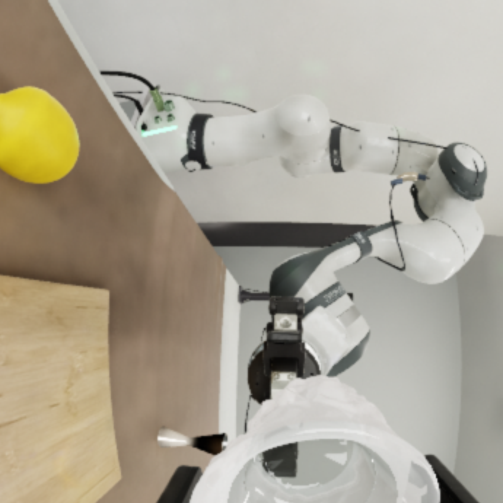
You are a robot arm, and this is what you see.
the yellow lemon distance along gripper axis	5 centimetres
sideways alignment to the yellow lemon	left 16 centimetres
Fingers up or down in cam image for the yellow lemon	up
